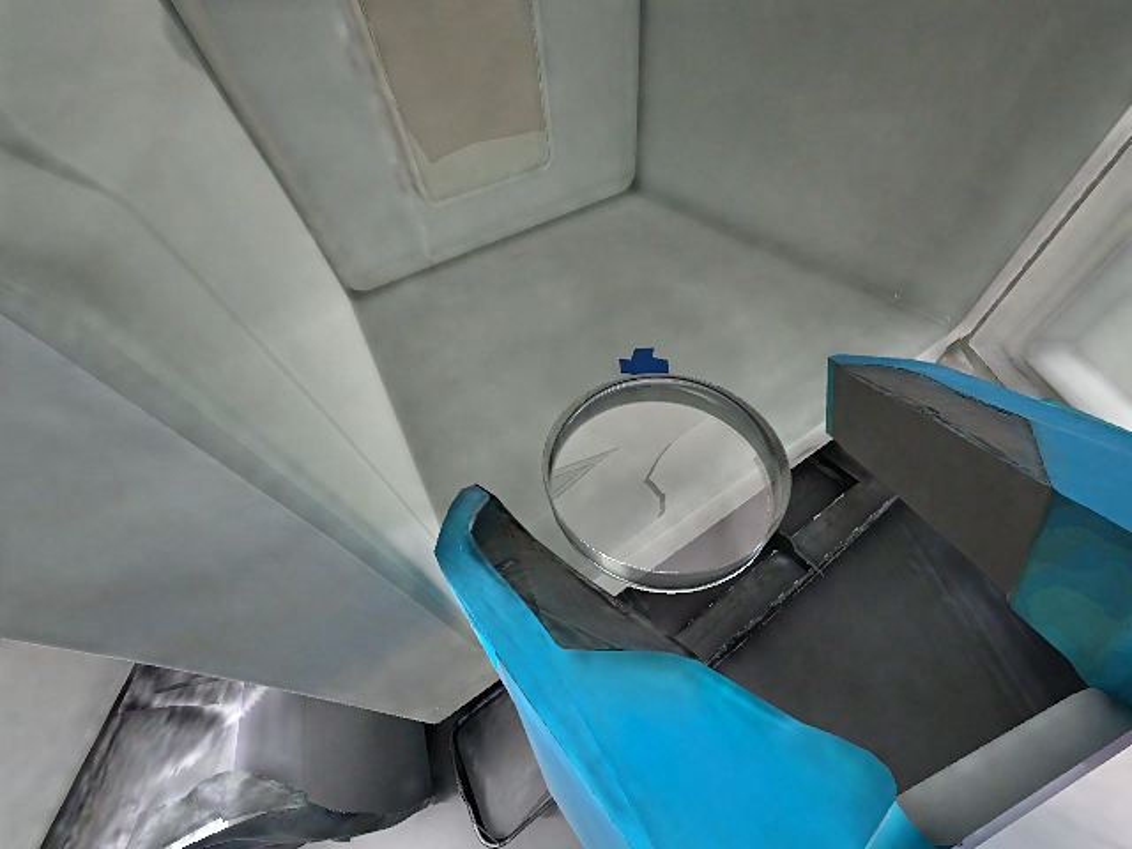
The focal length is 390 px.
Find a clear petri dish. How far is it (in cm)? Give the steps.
Location: (657, 501)
Edge pixels: (543, 482), (790, 482)
Apparent span = 790 - 543 = 247 px
Real span ≈ 9.3 cm
Depth = focal length · real span / apparent span = 390 · 9.3 / 247 = 14.7 cm
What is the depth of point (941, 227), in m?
0.190
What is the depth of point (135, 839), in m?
0.081
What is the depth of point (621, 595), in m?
0.185
